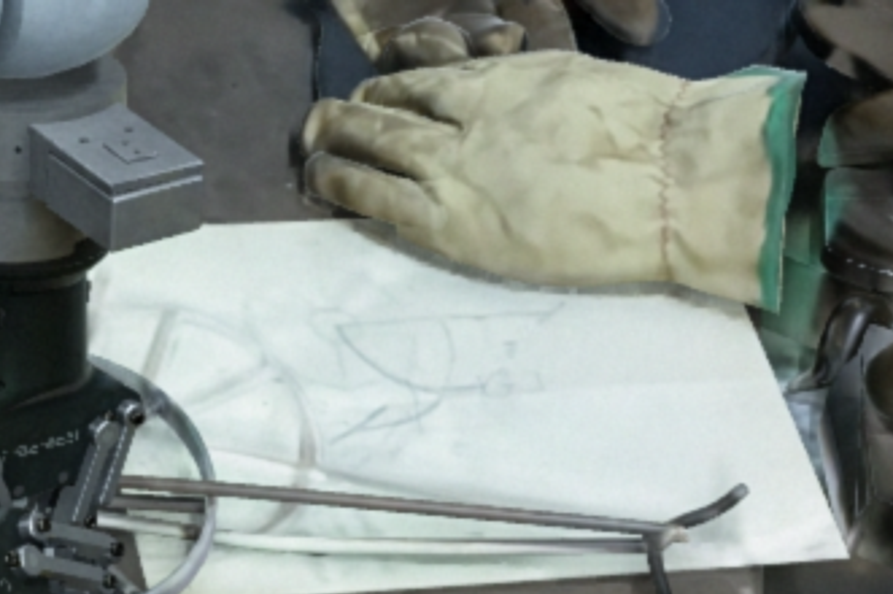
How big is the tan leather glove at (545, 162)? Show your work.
Physical size: about 22.8 cm
Edges: (299, 134), (790, 191)
Size in the image = sqrt((790 - 299)^2 + (191 - 134)^2) = 494 px
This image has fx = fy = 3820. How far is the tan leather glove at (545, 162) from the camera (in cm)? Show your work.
Depth = focal length * physical size / size in the image = 3820 * 22.8 / 494 = 176.3 cm
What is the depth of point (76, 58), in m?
1.330
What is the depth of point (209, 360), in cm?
164.7
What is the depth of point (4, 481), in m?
1.423
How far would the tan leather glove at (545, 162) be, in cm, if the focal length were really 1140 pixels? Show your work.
Depth = focal length * physical size / size in the image = 1140 * 22.8 / 494 = 52.6 cm
